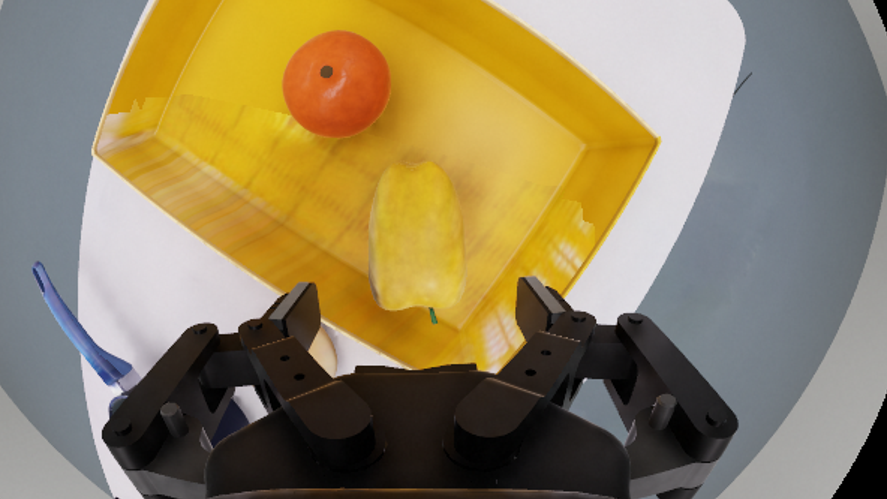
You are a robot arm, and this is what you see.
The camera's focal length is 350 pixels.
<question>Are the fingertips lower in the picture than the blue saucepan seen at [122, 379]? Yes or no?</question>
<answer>No</answer>
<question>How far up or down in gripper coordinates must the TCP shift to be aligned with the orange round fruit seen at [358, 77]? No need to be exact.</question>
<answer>Up: 11 cm</answer>
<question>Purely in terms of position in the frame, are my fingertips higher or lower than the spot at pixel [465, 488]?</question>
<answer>Higher</answer>
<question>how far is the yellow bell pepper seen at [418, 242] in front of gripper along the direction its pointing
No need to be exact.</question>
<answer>6 cm</answer>
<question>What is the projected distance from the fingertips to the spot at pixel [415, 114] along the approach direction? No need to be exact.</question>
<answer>13 cm</answer>
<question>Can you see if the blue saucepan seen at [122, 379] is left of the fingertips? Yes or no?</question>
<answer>Yes</answer>
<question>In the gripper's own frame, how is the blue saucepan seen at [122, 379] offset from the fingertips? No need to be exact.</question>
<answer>Left: 31 cm, then down: 15 cm, then forward: 6 cm</answer>
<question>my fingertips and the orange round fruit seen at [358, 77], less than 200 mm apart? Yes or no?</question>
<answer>Yes</answer>
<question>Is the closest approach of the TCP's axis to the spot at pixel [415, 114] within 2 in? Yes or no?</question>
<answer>No</answer>
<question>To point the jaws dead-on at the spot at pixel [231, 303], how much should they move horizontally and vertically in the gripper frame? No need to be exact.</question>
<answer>Left: 18 cm, then down: 8 cm</answer>
